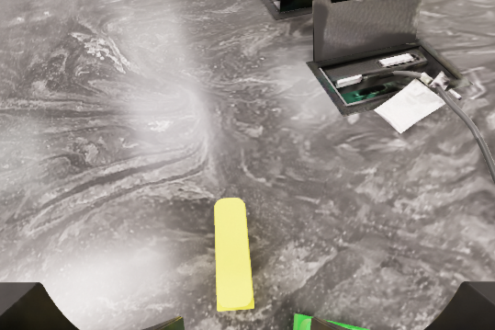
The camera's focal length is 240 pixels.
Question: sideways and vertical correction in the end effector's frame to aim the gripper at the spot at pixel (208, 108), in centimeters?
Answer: 5.5 cm to the left, 10.5 cm up

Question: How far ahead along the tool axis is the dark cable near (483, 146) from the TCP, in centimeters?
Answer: 19.7 cm

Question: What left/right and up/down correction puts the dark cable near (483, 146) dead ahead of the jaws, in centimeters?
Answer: 29.6 cm to the right, 6.4 cm up

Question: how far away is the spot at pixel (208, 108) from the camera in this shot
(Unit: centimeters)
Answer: 36.1 cm

